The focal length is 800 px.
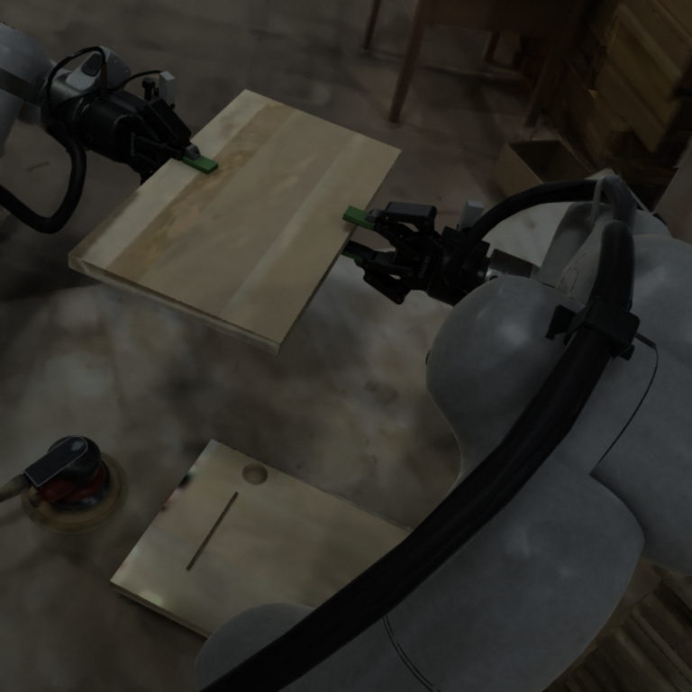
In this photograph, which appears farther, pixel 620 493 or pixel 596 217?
pixel 596 217

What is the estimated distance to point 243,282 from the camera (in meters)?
0.864

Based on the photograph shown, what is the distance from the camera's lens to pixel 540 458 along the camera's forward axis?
0.391m

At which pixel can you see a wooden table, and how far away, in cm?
[561,24], 183.2 cm

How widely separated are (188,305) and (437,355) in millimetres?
414

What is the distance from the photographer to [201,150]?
1.021 meters

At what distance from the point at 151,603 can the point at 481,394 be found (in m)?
0.648

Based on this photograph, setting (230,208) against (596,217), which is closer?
(596,217)

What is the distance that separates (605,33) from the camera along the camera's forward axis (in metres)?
1.833

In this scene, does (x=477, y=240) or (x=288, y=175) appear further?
(x=288, y=175)

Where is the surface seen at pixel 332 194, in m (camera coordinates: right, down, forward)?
(-0.017, -0.193, 1.017)

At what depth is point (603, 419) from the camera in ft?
1.424

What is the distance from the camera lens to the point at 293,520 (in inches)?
41.85

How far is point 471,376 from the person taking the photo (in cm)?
45.0

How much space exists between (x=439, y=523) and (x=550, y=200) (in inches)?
20.71

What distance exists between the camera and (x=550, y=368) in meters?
0.438

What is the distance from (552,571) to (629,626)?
556 mm

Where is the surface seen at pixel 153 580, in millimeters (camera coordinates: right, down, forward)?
(-232, 284, 966)
